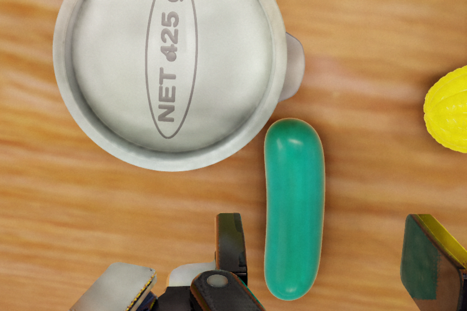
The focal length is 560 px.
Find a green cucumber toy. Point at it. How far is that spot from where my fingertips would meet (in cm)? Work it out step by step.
Where the fingertips would meet: pixel (319, 239), depth ≈ 16.7 cm
Green cucumber toy: pixel (287, 248), depth ≈ 20.9 cm
Forward = object depth − fingertip depth = 20.9 − 16.7 = 4.2 cm
Right of the fingertips ≈ -0.2 cm
Down from the fingertips ≈ 1.0 cm
Distance = √(forward² + right² + down²) = √(4.2² + (-0.2)² + 1.0²) = 4.3 cm
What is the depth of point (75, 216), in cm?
23.4
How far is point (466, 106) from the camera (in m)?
0.182
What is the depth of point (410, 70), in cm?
20.9
